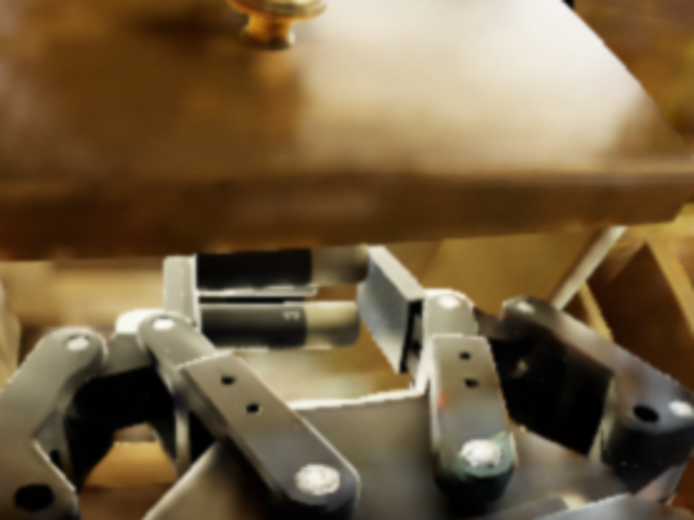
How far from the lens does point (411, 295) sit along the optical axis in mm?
146

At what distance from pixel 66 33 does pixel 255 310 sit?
0.304ft

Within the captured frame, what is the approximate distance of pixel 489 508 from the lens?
0.260 ft

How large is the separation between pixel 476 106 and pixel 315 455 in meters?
0.076

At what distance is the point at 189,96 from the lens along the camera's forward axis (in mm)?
100

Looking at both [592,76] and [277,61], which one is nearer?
[277,61]

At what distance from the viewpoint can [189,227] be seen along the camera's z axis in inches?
3.78

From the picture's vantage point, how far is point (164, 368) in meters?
0.104

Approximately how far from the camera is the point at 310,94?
10.7 centimetres

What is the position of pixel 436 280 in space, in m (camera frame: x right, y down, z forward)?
(0.037, 0.008, 0.239)

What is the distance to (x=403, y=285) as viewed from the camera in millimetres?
151

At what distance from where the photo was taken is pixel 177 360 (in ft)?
0.344

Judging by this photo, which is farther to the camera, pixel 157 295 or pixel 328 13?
pixel 157 295

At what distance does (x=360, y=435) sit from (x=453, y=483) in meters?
0.020

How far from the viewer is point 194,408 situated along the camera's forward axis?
0.093 metres

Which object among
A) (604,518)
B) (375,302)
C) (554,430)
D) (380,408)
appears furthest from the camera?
(375,302)

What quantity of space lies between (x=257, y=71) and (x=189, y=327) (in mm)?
54

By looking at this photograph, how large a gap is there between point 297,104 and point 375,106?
15mm

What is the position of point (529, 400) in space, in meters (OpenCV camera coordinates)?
(0.047, 0.035, 0.140)

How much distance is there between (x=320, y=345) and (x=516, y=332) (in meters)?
0.062

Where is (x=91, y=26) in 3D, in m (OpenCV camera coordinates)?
(-0.053, -0.051, 0.109)

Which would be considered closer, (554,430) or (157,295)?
(554,430)

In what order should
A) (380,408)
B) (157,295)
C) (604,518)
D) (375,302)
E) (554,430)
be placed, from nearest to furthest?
1. (604,518)
2. (380,408)
3. (554,430)
4. (375,302)
5. (157,295)
